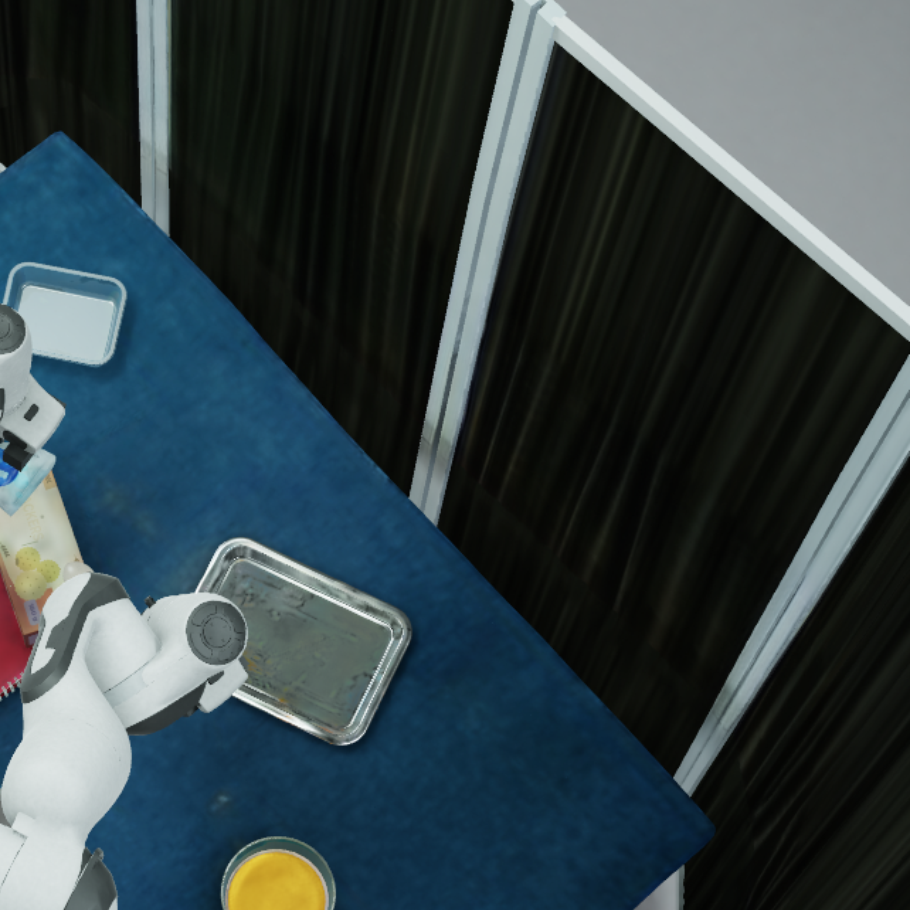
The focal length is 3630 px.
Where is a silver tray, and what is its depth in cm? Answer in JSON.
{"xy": [299, 632], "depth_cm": 430.3}
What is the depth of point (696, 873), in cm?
472.9
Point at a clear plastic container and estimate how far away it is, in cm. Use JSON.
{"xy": [88, 313], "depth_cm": 442.9}
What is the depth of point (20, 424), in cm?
406.1
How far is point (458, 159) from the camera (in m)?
3.841
